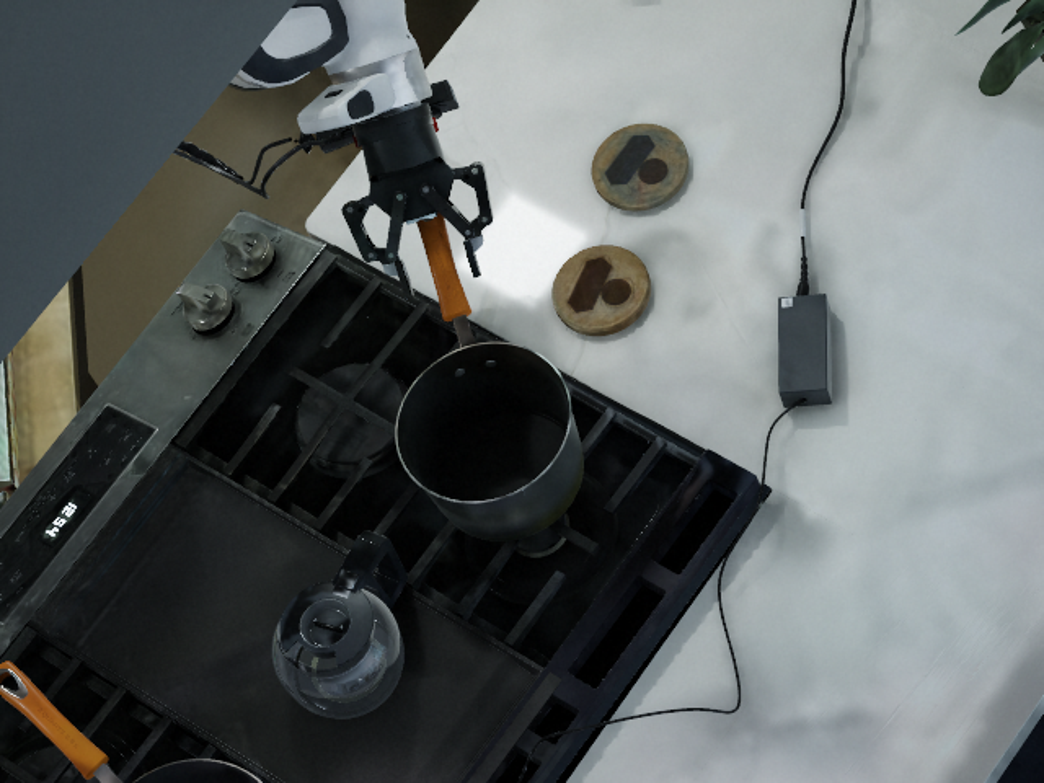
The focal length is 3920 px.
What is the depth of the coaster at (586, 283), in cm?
399.9
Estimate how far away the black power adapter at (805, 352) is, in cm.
395.5
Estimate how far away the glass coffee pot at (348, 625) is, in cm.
370.7
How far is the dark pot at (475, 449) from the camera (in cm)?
374.4
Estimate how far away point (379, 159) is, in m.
3.69
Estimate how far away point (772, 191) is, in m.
3.90
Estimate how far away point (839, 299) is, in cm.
383.2
